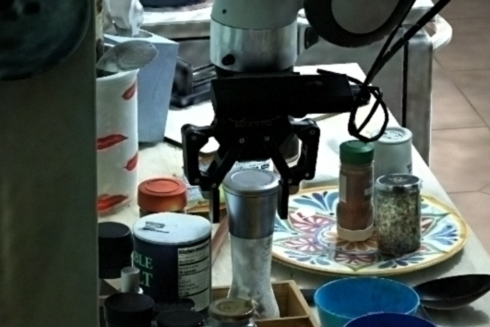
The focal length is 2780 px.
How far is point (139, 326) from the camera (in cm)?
279.6
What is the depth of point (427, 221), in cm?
333.7
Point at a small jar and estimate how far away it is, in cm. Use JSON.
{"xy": [390, 239], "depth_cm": 323.8}
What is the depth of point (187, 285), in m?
2.95
